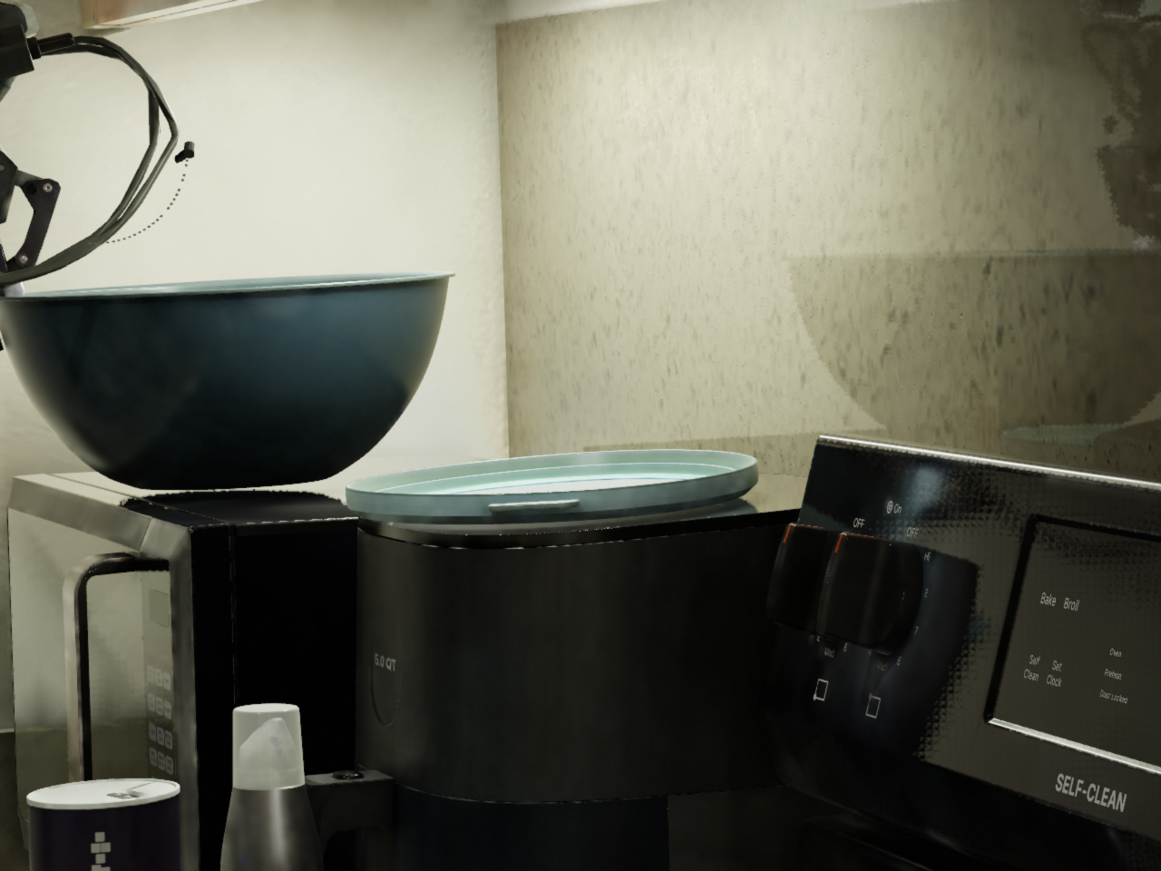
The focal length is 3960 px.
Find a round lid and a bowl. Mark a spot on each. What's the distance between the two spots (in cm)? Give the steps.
Round lid: pixel (585, 479), depth ≈ 221.6 cm
Bowl: pixel (111, 387), depth ≈ 239.4 cm
Offset across the image ≈ 29.2 cm
Depth offset = 239.4 − 221.6 = 17.8 cm
Total distance = √(offset across the image² + depth offset²) = √(29.2² + 17.8²) = 34.2 cm
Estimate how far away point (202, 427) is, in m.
2.396
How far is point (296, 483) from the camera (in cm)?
246.7
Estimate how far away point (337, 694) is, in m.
2.286
